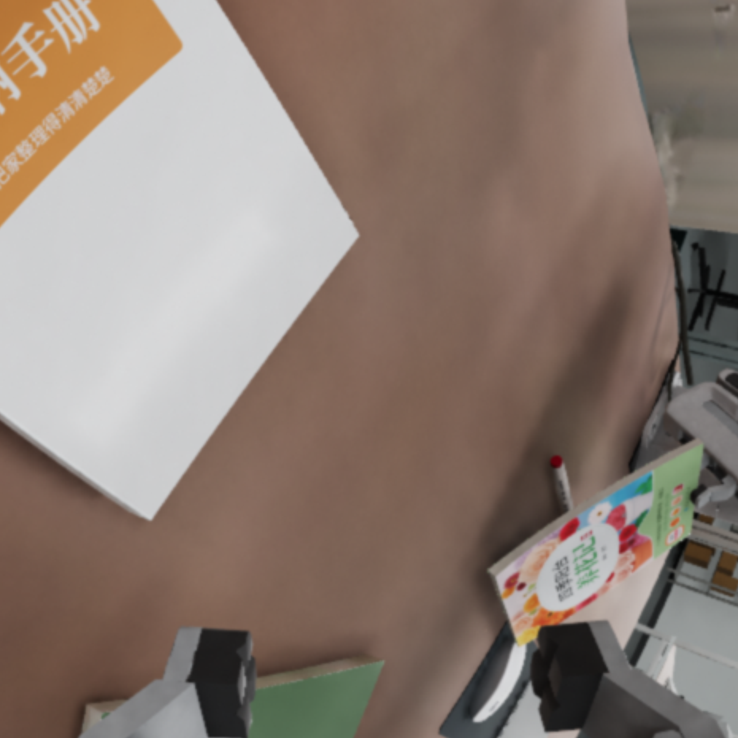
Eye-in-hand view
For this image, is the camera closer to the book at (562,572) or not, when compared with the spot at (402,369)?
No
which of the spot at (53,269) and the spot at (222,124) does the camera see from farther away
The spot at (222,124)
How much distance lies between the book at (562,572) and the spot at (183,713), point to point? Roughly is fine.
55 cm
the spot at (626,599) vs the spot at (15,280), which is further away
The spot at (626,599)
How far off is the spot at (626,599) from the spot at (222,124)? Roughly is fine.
124 cm
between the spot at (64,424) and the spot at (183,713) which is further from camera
The spot at (64,424)
